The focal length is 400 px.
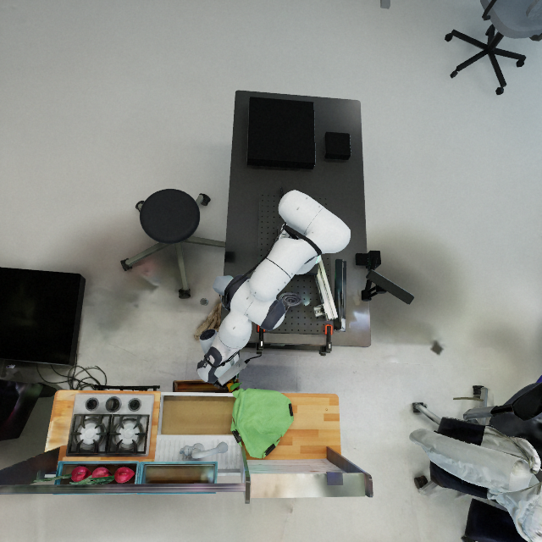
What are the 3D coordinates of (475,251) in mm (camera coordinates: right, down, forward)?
(1320, -128, 2578)

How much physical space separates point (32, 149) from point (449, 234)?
269.2cm

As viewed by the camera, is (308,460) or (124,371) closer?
(308,460)

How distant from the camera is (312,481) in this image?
111.1cm

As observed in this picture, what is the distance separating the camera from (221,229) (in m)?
2.442

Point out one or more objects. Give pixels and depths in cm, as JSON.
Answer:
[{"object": "stool", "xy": [175, 224], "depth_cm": 198.2}, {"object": "stove", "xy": [121, 434], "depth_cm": 150.1}, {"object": "jacket", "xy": [495, 477], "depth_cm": 138.2}, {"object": "toy radish", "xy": [121, 474], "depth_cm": 133.3}, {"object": "green towel", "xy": [253, 407], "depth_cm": 159.5}]

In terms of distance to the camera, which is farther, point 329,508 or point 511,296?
point 511,296

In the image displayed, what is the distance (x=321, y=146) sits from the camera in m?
1.860

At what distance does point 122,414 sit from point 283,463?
2.087 ft

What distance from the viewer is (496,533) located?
153.2 centimetres

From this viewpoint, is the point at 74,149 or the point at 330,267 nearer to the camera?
the point at 330,267

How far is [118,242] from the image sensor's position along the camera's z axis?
234.9cm

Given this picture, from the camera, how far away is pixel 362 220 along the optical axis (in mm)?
1760

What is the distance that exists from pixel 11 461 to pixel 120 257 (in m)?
1.140

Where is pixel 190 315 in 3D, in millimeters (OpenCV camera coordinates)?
(-457, 251, 2259)

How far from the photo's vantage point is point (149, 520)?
6.330 feet

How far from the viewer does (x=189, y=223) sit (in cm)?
199.2

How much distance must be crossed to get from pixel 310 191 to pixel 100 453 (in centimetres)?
133.8
